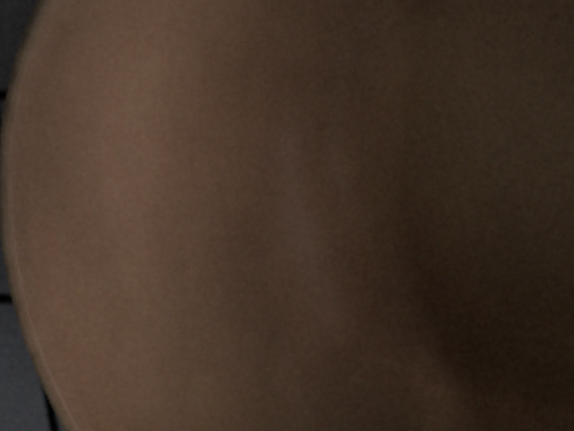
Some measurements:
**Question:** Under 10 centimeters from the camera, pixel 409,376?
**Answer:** Nope

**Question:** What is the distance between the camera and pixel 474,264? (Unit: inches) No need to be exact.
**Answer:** ~9 inches

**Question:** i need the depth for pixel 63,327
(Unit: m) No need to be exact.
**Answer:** ~0.20 meters

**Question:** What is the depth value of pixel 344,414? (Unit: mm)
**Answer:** ~226 millimeters

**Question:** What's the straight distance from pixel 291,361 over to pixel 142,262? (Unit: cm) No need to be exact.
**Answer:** ~3 centimeters

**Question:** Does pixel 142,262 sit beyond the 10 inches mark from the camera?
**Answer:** Nope

